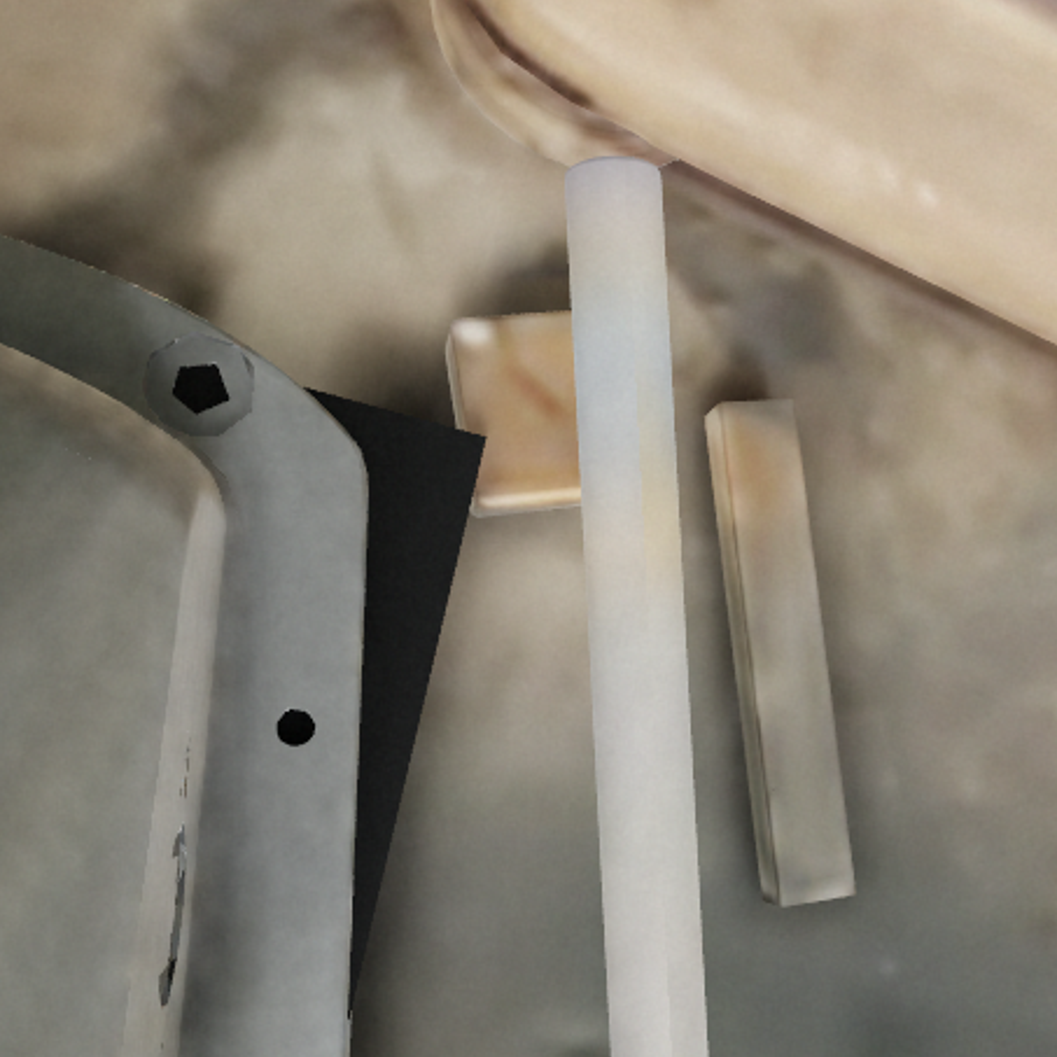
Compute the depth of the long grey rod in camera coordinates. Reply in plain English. 14.1 cm.
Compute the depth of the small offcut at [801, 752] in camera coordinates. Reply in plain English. 23.5 cm.
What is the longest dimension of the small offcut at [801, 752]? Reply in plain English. About 9.4 cm, I think.
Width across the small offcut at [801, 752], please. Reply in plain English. Something like 1.8 cm.
